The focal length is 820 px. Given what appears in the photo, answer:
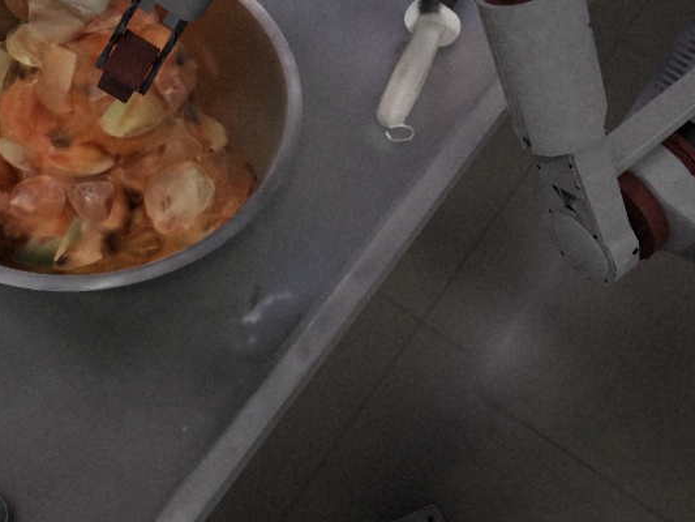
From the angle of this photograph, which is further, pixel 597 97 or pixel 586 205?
pixel 586 205

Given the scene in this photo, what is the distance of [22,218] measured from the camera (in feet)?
1.978

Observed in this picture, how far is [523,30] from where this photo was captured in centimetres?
40.4

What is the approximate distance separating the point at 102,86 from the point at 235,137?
20.1 cm

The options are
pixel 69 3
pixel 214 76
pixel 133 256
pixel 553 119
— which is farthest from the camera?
pixel 214 76

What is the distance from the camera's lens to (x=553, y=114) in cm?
43.6

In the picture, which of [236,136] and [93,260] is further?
[236,136]

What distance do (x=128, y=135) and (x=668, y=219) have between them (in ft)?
1.254

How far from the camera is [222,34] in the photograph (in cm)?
70.8

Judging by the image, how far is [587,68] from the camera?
1.394 feet

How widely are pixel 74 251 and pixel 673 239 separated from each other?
0.408 meters

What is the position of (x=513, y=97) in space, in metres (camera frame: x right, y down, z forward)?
(0.089, -0.088, 0.442)

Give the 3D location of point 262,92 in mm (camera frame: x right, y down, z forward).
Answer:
(-70, -141, 689)

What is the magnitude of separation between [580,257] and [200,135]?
13.00 inches

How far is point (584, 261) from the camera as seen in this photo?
0.525m

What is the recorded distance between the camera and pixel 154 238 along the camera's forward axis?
0.643m

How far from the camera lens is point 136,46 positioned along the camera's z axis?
18.75 inches
